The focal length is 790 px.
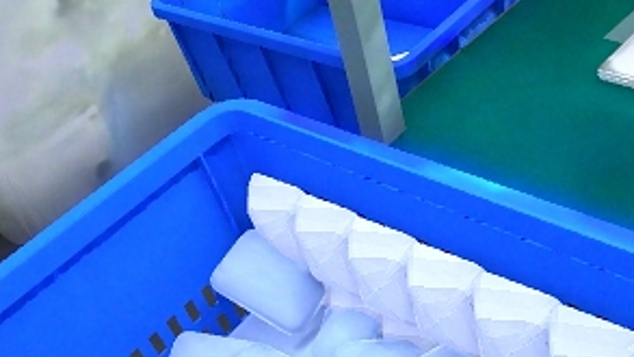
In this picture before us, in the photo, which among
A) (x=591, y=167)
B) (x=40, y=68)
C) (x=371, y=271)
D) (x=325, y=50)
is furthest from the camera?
(x=40, y=68)

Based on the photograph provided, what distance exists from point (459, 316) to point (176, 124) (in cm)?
170.1

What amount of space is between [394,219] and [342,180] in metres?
0.059

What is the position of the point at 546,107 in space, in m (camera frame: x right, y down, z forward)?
(0.241, -0.075, 0.816)

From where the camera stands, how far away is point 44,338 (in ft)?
2.272

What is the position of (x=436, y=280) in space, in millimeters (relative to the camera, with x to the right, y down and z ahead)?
(94, 80, 616)

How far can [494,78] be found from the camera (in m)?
0.878

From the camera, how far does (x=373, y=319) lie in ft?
2.387

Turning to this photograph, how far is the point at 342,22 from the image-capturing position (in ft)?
2.468

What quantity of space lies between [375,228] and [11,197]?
1.606 m

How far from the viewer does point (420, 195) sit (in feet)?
2.033

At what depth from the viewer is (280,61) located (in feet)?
3.471

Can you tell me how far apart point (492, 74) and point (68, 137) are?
4.555 ft

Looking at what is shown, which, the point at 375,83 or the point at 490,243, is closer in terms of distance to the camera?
the point at 490,243

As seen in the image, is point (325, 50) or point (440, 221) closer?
point (440, 221)

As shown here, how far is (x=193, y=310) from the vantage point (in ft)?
5.923

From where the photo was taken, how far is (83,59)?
196.3 cm

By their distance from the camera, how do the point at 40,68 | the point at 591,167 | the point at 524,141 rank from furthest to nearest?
1. the point at 40,68
2. the point at 524,141
3. the point at 591,167

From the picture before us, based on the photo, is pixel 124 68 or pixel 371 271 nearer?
pixel 371 271

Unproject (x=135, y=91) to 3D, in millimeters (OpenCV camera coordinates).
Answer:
(-468, -223, 2089)

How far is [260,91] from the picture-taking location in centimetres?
114.9

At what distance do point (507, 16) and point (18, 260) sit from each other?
0.635 m

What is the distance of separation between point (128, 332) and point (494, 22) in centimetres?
56.4
